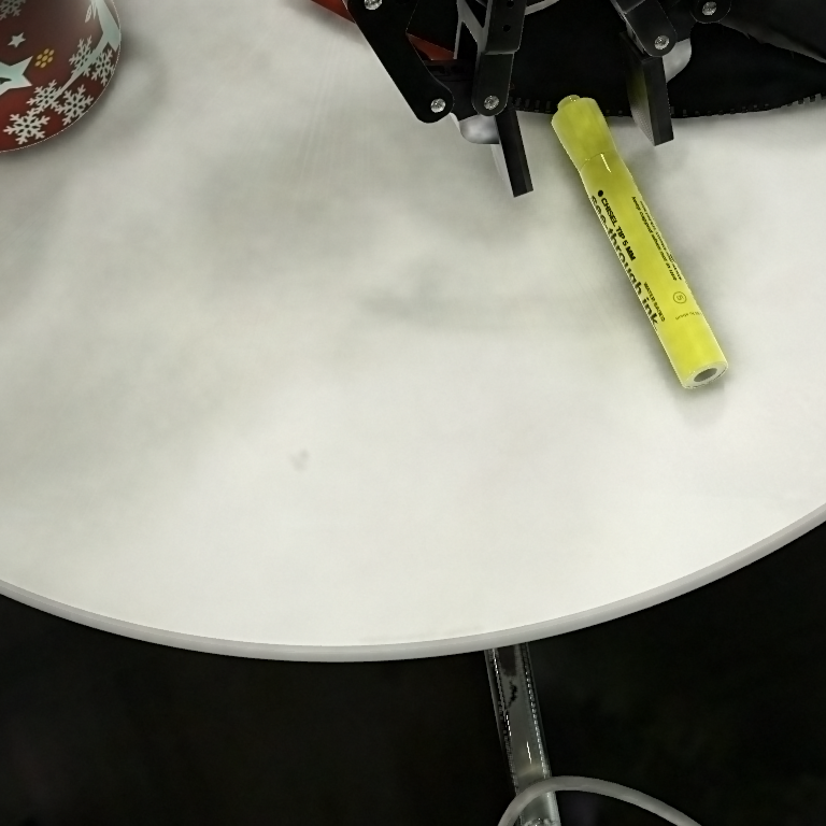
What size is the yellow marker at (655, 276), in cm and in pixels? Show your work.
Physical size ≈ 9.2 cm
Edges: (595, 156), (709, 382)
Size in pixels = √((709 - 595)² + (382 - 156)²) = 253 px
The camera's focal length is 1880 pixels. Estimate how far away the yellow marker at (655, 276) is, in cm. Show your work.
Distance = focal length × physical size / size in pixels = 1880 × 9.2 / 253 = 68.4 cm
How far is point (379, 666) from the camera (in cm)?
135.2
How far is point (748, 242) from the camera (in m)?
0.675
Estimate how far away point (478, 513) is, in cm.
64.5
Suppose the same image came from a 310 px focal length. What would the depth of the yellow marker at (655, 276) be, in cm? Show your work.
Distance = focal length × physical size / size in pixels = 310 × 9.2 / 253 = 11.3 cm
